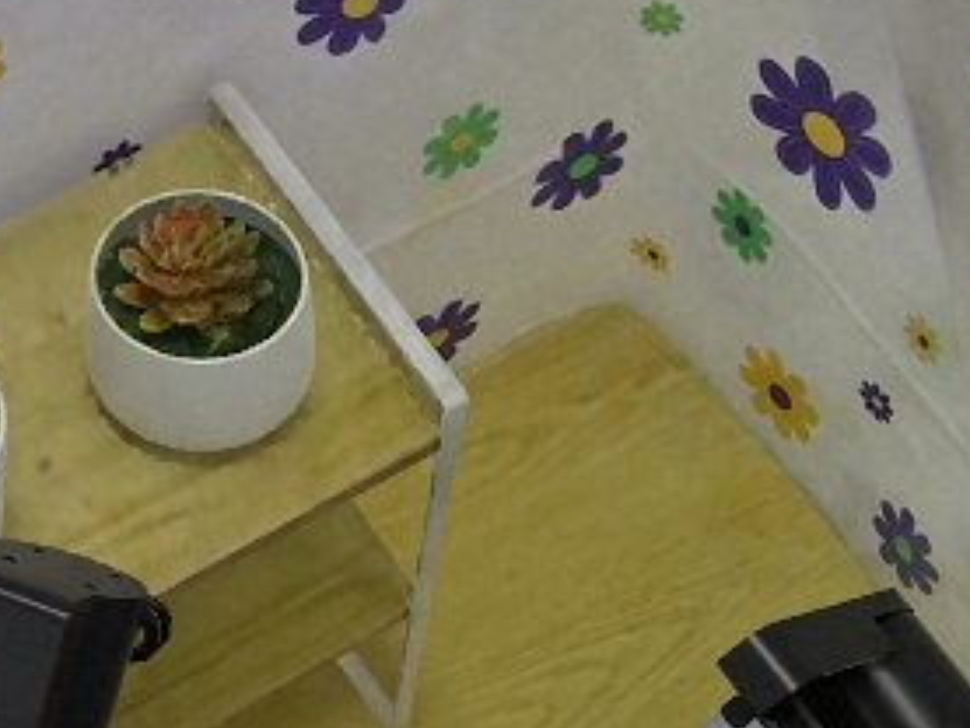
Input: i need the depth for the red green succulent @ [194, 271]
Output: roughly 78.1 centimeters
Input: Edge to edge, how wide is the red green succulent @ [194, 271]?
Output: roughly 9.3 centimeters
